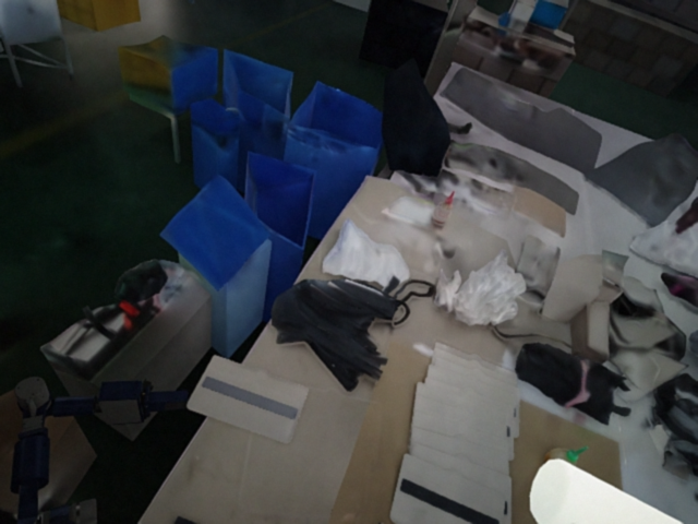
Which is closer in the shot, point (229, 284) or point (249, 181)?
point (229, 284)

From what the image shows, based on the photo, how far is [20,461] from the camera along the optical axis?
81.1cm

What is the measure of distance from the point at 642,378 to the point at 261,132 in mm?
2104

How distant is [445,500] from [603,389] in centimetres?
68.0

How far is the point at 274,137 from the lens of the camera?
2.323 metres

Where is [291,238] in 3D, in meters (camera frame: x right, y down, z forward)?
(-0.319, -0.131, 2.323)

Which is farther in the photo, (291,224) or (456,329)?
(291,224)

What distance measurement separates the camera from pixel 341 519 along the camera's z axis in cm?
97.5

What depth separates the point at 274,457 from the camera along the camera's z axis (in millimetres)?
1027

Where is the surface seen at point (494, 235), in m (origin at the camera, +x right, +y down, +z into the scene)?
(0.637, -0.117, 1.823)

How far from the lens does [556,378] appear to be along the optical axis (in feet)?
4.371

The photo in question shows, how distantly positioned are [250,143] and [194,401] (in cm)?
176.2

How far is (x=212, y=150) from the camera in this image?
2387 mm

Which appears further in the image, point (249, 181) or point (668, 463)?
point (249, 181)

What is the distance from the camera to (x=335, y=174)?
229.2 cm

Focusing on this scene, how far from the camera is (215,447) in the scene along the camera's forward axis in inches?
39.84

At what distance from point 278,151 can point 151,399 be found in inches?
65.67
